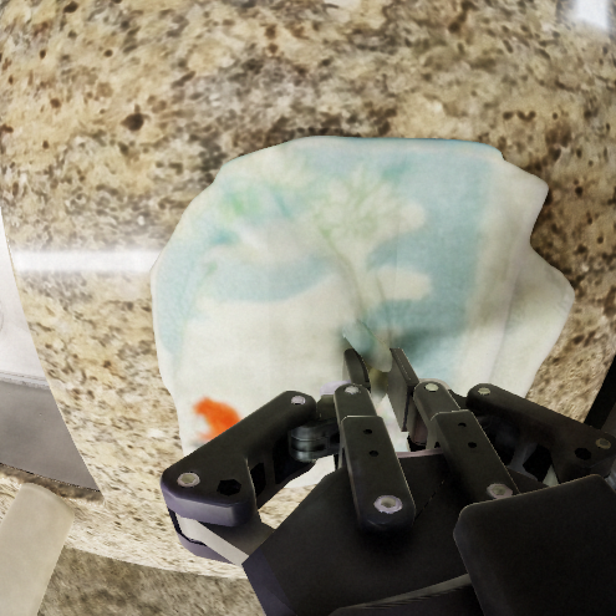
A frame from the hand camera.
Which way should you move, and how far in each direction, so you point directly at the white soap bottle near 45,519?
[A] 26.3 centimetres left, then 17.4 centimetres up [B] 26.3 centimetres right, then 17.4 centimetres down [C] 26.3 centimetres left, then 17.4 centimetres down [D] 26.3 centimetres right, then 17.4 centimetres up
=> C
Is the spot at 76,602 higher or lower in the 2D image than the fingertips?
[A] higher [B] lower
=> B
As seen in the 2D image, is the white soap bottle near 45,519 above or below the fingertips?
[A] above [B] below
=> B
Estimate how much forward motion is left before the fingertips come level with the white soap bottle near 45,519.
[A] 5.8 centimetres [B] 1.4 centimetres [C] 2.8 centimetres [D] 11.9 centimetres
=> B
